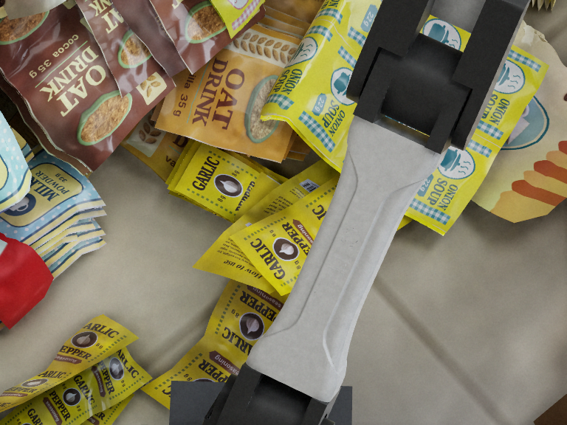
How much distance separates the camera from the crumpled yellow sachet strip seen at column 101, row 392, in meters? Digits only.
1.76
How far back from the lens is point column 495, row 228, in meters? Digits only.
1.84
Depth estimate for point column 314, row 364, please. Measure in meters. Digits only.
1.44
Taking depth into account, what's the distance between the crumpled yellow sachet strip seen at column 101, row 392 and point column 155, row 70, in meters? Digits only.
0.28
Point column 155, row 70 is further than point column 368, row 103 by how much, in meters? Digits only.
0.35
